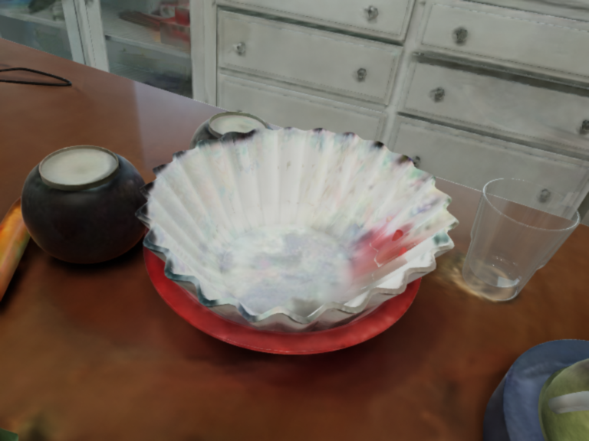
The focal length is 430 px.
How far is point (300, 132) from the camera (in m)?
0.274
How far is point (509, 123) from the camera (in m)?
1.371
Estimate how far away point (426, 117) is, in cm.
144.6
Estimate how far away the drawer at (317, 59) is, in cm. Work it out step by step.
True size ~ 63.8 cm
Edges: (218, 39), (396, 76)
Size in the image = sqrt((396 - 218)**2 + (76 - 39)**2) = 182 px
Distance = focal length * true size / size in the image = 430 * 63.8 / 182 = 150.7 cm
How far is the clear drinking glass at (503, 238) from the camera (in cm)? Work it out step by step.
True size ~ 7.4 cm
Edges: (466, 283), (546, 187)
Size in the image = sqrt((546 - 466)**2 + (283 - 187)**2) = 125 px
Distance = focal length * true size / size in the image = 430 * 7.4 / 125 = 25.5 cm
